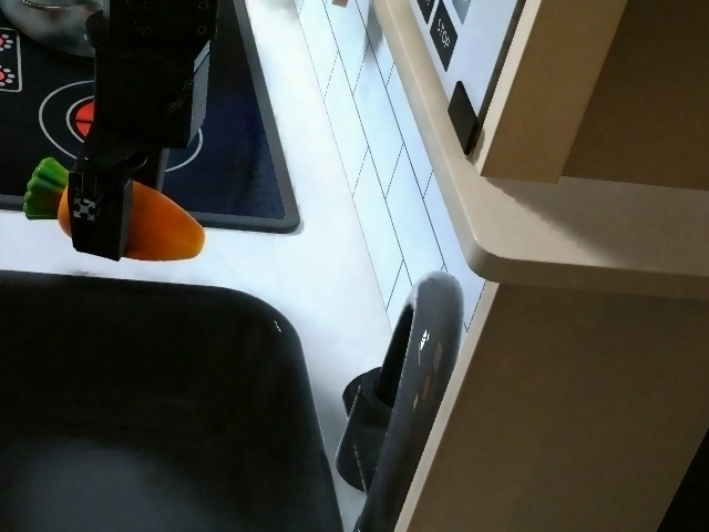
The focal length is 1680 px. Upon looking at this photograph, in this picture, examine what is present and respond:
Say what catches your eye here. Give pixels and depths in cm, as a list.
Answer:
- carrot (151, 218): 78.7 cm

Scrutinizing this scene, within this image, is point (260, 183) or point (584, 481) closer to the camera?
point (584, 481)

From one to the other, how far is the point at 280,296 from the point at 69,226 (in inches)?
4.70

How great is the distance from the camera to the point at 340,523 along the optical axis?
28.72 inches

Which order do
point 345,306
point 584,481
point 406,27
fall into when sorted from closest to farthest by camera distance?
point 406,27
point 584,481
point 345,306

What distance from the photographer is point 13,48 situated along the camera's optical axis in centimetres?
96.7

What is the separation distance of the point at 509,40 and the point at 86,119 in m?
0.494

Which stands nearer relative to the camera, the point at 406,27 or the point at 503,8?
the point at 503,8

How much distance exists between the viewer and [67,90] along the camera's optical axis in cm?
94.6

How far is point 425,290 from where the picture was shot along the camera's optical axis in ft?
2.132

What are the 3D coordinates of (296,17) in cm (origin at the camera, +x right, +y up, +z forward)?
(-3.8, 16.1, 108.6)

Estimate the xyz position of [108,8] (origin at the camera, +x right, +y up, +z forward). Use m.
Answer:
(-0.107, 0.112, 0.730)

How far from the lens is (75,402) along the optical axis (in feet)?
2.739

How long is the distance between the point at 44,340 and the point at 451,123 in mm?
370

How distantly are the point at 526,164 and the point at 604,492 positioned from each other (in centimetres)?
15.6

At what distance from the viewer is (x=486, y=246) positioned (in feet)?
1.505

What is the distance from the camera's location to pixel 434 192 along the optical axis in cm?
80.5

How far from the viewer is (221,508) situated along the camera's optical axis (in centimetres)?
80.9
